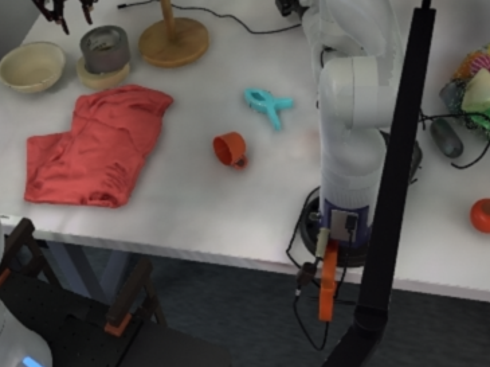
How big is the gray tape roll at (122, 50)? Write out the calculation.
Actual size ≈ 10.1 cm
Edges: (83, 56), (128, 41)
Size in pixels = sqrt((128 - 83)^2 + (56 - 41)^2) = 47 px
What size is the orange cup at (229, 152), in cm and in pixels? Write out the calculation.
Actual size ≈ 6.2 cm
Edges: (227, 133), (232, 166)
Size in pixels = sqrt((232 - 227)^2 + (166 - 133)^2) = 33 px
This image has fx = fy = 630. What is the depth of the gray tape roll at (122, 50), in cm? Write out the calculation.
Distance = focal length * actual size / size in pixels = 630 * 10.1 / 47 = 135.4 cm
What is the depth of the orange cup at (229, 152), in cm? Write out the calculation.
Distance = focal length * actual size / size in pixels = 630 * 6.2 / 33 = 118.4 cm
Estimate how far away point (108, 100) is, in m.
1.297
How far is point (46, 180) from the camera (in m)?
1.179
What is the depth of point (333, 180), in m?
0.911
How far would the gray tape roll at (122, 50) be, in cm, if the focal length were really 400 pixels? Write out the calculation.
Distance = focal length * actual size / size in pixels = 400 * 10.1 / 47 = 86.0 cm
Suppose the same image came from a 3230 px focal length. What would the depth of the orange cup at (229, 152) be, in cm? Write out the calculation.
Distance = focal length * actual size / size in pixels = 3230 * 6.2 / 33 = 606.8 cm
